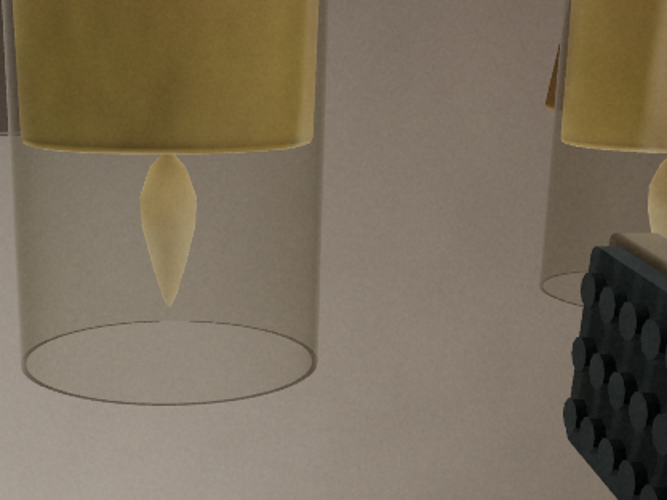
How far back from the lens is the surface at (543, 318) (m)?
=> About 1.933 m
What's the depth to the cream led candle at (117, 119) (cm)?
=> About 13.7 cm
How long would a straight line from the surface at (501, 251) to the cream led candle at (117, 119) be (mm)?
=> About 1752 mm
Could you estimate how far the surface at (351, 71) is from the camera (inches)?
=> About 64.9 in
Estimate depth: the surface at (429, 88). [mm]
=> About 1726 mm
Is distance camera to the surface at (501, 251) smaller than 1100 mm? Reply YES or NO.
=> NO
